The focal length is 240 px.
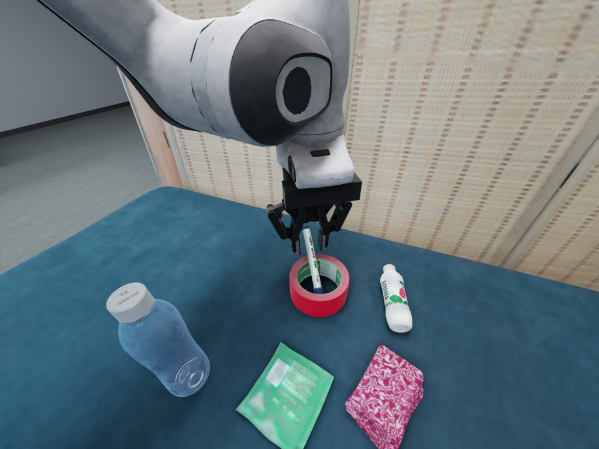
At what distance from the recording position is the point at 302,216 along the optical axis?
358 millimetres

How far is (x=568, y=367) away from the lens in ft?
1.06

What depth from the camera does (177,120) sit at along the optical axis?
24.1 centimetres

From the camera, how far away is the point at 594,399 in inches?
11.60

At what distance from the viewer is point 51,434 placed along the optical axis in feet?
0.93

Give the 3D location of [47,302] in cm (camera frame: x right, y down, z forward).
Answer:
(-45.5, 14.1, 42.9)

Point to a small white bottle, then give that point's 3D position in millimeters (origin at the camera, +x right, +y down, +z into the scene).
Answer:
[401, 319], at (150, 140, 348)

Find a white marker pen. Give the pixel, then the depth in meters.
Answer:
(306, 232), 0.429 meters

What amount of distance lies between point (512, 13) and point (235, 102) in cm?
47.5

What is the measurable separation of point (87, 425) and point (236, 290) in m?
0.24

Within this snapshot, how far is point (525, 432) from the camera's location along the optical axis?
0.27 m

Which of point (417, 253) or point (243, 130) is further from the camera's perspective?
point (417, 253)

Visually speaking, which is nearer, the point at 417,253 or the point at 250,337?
the point at 250,337

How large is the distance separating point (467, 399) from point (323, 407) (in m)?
0.18

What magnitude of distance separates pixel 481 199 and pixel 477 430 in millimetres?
444

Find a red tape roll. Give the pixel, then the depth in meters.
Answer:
(335, 270), 0.425 meters

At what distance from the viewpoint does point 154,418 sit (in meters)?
0.29

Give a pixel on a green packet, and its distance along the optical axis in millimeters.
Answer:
(285, 388), 306 millimeters

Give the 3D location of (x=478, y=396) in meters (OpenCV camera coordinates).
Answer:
(0.227, 0.218, 0.300)

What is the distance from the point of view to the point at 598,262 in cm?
57.1

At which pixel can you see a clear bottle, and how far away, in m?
[147, 343], 0.221 m

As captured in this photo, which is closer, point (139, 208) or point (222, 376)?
point (222, 376)
